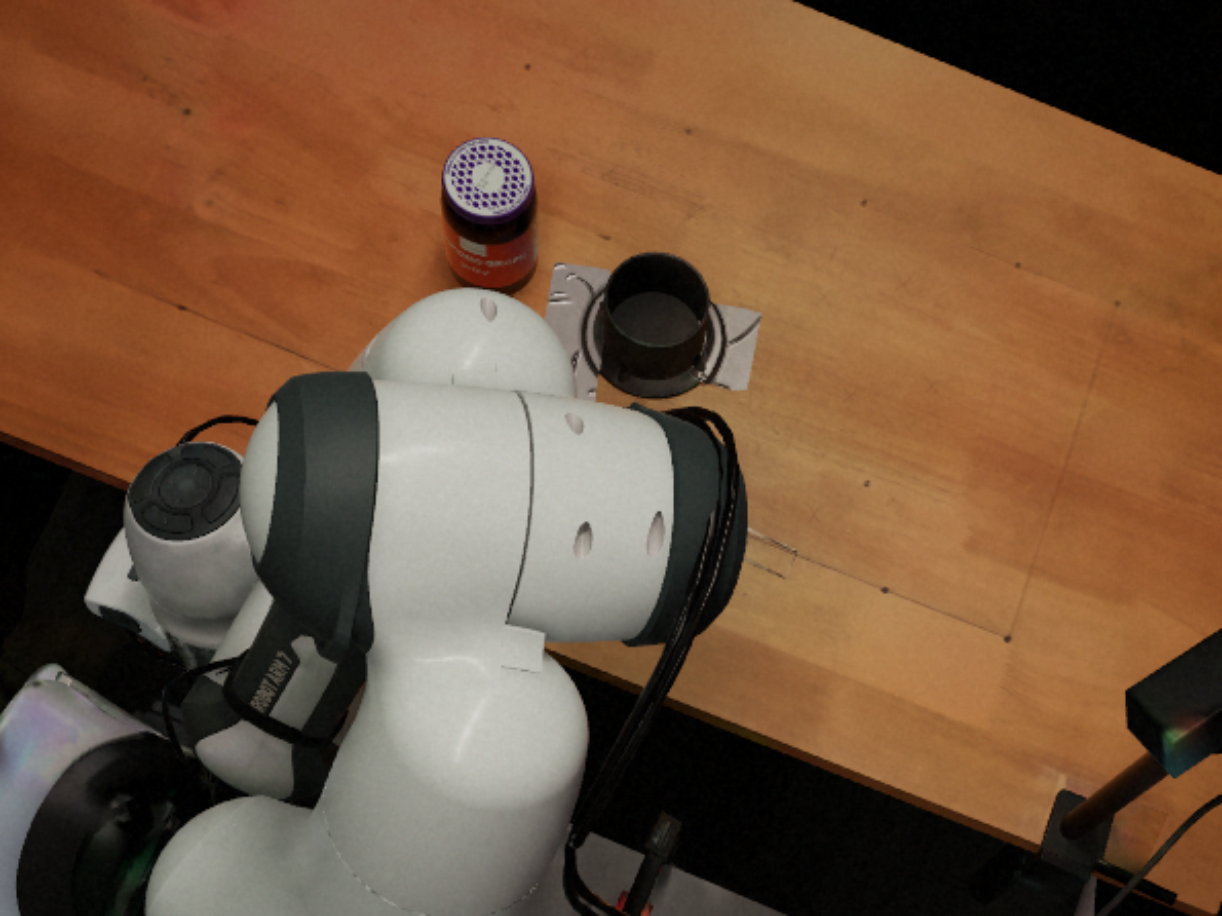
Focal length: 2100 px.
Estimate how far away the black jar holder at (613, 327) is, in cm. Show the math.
True span ≈ 11.3 cm
Edges: (651, 252), (655, 400)
Span in the image = √((655 − 651)² + (400 − 252)²) = 148 px
Depth = focal length × true span / span in the image = 2100 × 11.3 / 148 = 160.3 cm
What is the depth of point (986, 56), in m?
2.19
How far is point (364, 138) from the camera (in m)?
1.67
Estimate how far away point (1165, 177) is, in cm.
174.9
